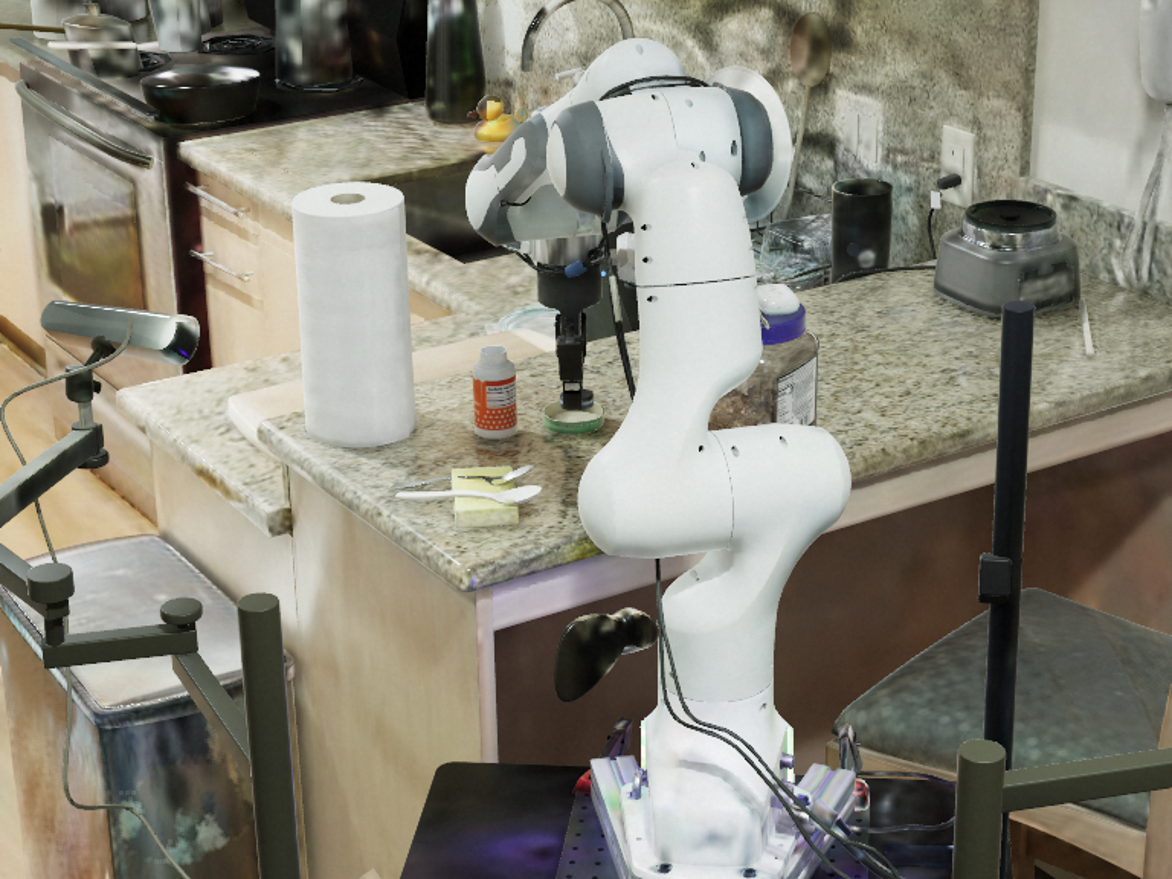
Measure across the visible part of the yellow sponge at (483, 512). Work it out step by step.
Real size ≈ 6.9 cm
Opposite edges: (454, 512), (518, 512)
Size in the image = 518 − 454 = 64 px
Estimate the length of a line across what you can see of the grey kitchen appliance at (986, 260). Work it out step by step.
Real size ≈ 18.7 cm
Opposite edges: (936, 260), (1078, 260)
Size in the image = 1078 − 936 = 142 px
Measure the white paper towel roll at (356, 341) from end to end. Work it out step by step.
Real size ≈ 30.6 cm
Opposite edges: (346, 183), (363, 447)
Size in the image = √((363 − 346)² + (447 − 183)²) = 265 px
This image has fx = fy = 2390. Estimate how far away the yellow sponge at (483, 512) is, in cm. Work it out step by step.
Depth = focal length × real size / size in the image = 2390 × 6.9 / 64 = 257.7 cm
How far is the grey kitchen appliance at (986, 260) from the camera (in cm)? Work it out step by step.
Depth = focal length × real size / size in the image = 2390 × 18.7 / 142 = 314.7 cm
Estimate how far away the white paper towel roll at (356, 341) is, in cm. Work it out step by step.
Depth = focal length × real size / size in the image = 2390 × 30.6 / 265 = 276.0 cm
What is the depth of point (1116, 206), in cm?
325.2
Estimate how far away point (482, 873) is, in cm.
237.0
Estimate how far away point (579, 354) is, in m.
2.740
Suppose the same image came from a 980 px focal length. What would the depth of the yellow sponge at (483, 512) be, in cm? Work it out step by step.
Depth = focal length × real size / size in the image = 980 × 6.9 / 64 = 105.7 cm
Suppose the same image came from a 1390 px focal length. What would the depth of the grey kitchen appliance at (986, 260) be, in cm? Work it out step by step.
Depth = focal length × real size / size in the image = 1390 × 18.7 / 142 = 183.0 cm
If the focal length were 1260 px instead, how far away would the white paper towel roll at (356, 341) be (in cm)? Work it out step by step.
Depth = focal length × real size / size in the image = 1260 × 30.6 / 265 = 145.5 cm
